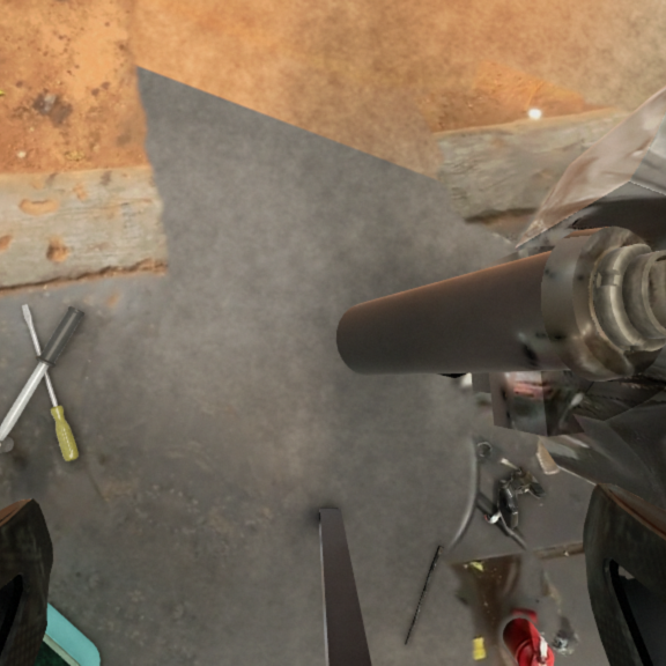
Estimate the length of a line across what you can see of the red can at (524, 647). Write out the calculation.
True size ≈ 6.8 cm
Edges: (513, 657), (541, 635)
Size in pixels = √((541 - 513)² + (657 - 635)²) = 36 px
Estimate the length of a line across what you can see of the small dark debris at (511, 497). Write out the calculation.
True size ≈ 13.0 cm
Edges: (488, 522), (532, 476)
Size in pixels = √((532 - 488)² + (522 - 476)²) = 64 px
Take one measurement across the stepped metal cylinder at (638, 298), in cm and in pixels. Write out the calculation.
True size ≈ 4.0 cm
Edges: (630, 245), (647, 351)
Size in pixels = √((647 - 630)² + (351 - 245)²) = 107 px
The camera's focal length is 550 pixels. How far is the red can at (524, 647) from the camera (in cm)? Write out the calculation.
Depth = focal length × true size / size in pixels = 550 × 6.8 / 36 = 103.9 cm
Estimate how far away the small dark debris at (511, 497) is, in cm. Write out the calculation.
Depth = focal length × true size / size in pixels = 550 × 13.0 / 64 = 111.7 cm
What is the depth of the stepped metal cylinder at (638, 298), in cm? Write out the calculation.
Depth = focal length × true size / size in pixels = 550 × 4.0 / 107 = 20.6 cm
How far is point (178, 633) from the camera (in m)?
1.103
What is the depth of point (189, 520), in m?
1.116
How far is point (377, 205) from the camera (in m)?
1.165
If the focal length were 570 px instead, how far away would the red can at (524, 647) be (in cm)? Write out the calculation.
Depth = focal length × true size / size in pixels = 570 × 6.8 / 36 = 107.7 cm
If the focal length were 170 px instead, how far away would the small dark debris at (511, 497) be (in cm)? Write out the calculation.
Depth = focal length × true size / size in pixels = 170 × 13.0 / 64 = 34.5 cm
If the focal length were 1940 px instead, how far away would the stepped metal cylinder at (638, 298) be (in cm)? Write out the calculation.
Depth = focal length × true size / size in pixels = 1940 × 4.0 / 107 = 72.5 cm
